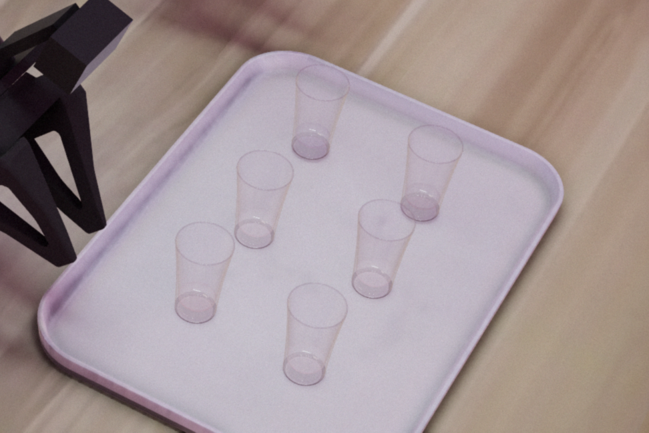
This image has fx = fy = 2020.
**Question:** I'm curious how long the clear shot glass at (311,314) is. (in inches)
**Answer:** about 2.3 inches

**Question:** How wide is the clear shot glass at (311,314) where the fingers would close on it (inches)?
**Answer:** about 1.1 inches

**Question:** Tell me the distance from the viewpoint to the clear shot glass at (311,314). (in inches)
**Answer:** about 44.0 inches

